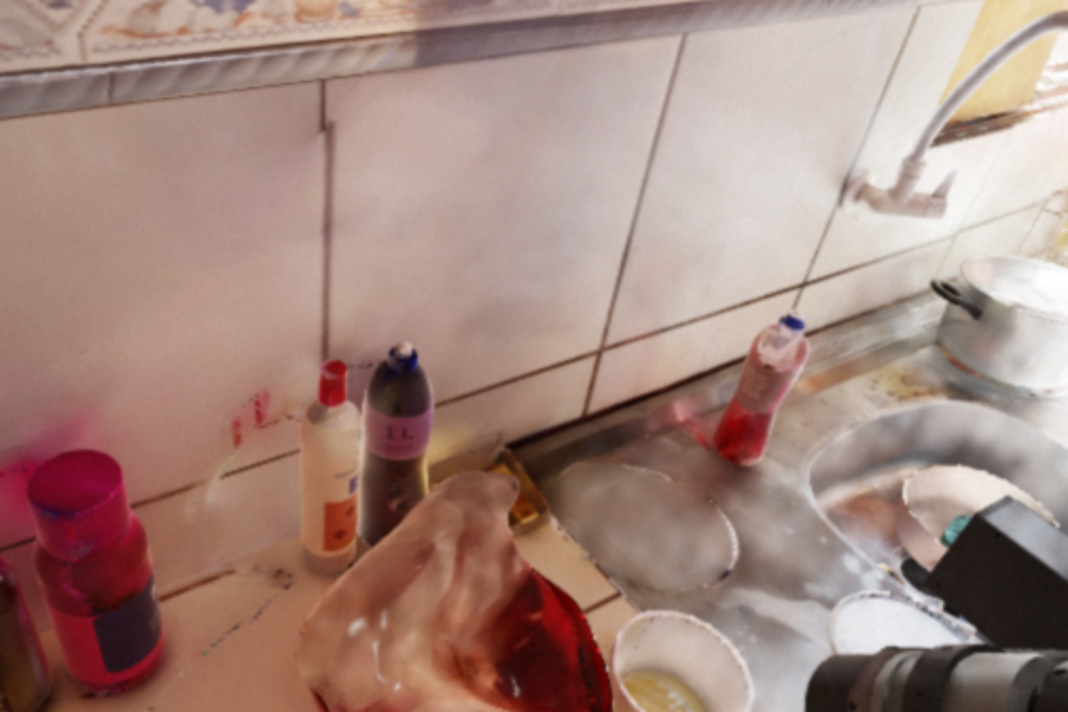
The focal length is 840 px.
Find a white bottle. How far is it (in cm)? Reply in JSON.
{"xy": [323, 458], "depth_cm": 76.1}
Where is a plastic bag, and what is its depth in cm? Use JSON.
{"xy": [448, 666], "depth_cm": 68.1}
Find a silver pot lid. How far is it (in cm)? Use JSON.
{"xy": [1011, 285], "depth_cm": 124.0}
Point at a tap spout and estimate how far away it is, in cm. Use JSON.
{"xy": [980, 75], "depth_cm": 92.6}
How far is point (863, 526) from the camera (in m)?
1.187
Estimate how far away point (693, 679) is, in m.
0.794
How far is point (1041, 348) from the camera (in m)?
1.164
